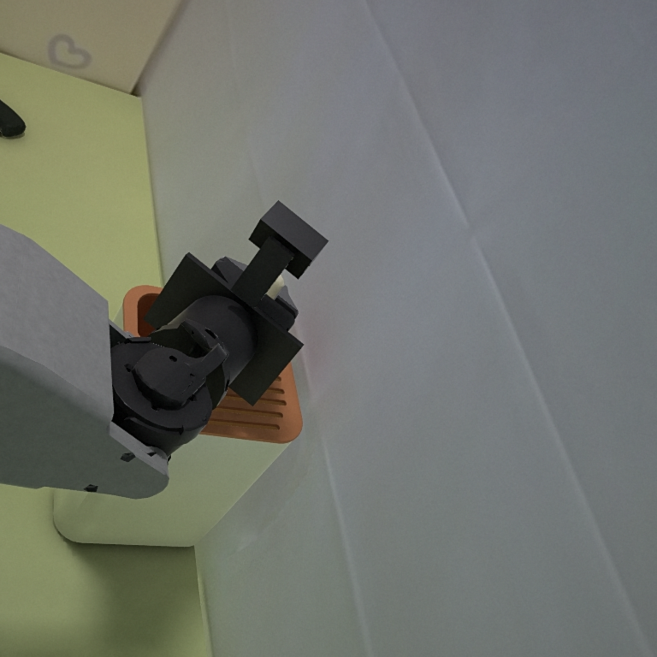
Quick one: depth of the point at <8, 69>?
It's roughly 39.3 in from the lens.

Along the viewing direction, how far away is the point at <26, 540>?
24.8 in or so.

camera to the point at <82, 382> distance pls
Close to 13.6 in.

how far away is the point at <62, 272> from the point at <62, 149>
25.2 in or so.

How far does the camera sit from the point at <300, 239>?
The camera is 18.8 in from the point at <300, 239>.

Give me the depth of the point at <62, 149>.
I'd say 37.7 in.

